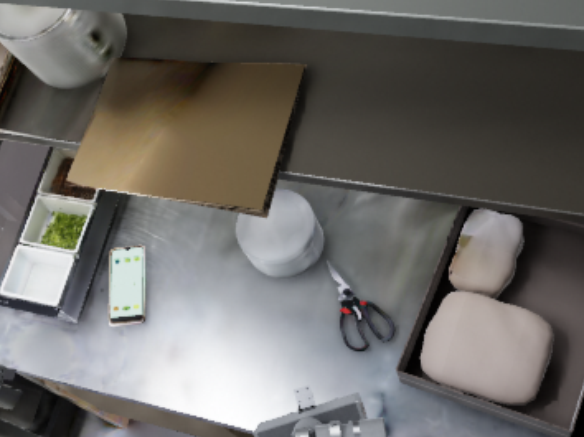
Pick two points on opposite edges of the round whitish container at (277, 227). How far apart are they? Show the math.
True size ≈ 14.7 cm
Endpoints: (242, 250), (309, 207)
Apparent size = √((309 - 242)² + (250 - 207)²) = 80 px
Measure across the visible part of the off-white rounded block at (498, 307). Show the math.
True size ≈ 16.8 cm
Endpoints: (452, 291), (550, 326)
Apparent size = √((550 - 452)² + (326 - 291)²) = 104 px
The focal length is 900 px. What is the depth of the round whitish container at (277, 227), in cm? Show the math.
Distance = focal length · true size / apparent size = 900 · 14.7 / 80 = 165.4 cm
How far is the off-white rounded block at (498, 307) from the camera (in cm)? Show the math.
Distance = focal length · true size / apparent size = 900 · 16.8 / 104 = 145.4 cm
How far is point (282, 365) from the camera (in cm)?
166.1
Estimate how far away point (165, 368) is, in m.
1.721
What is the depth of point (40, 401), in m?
2.448
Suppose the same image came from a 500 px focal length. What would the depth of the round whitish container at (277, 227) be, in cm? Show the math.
Distance = focal length · true size / apparent size = 500 · 14.7 / 80 = 91.9 cm
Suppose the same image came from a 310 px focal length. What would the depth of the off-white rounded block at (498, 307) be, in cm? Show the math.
Distance = focal length · true size / apparent size = 310 · 16.8 / 104 = 50.1 cm
